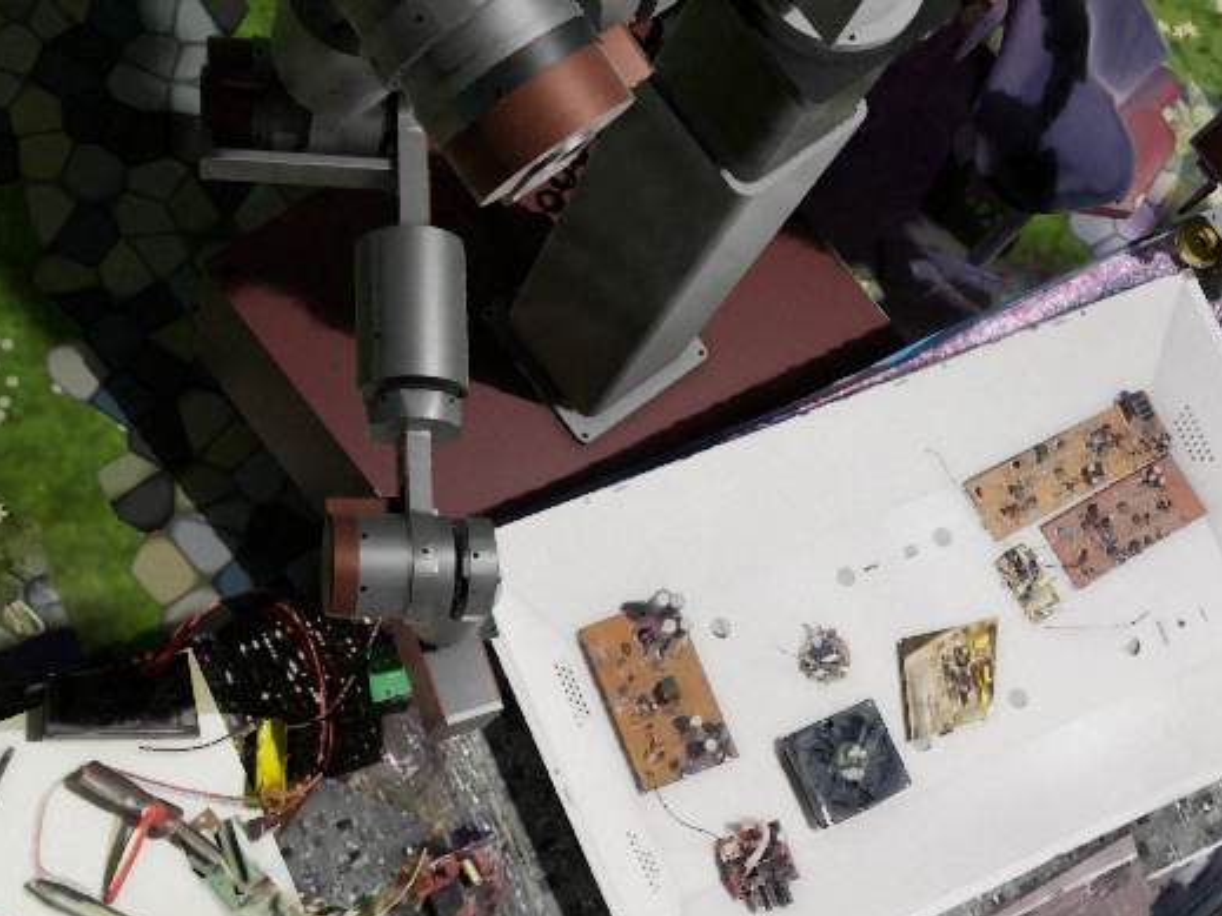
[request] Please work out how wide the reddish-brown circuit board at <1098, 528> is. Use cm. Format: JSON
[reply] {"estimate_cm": 6}
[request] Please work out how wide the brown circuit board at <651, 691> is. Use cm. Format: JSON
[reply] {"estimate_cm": 8}
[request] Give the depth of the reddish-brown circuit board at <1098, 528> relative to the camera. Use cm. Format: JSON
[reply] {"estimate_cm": 177}
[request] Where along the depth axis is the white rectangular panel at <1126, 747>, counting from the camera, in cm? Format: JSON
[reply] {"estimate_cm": 171}
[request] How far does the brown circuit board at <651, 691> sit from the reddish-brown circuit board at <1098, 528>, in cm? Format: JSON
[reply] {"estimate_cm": 44}
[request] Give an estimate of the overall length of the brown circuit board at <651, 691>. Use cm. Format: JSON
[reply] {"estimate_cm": 14}
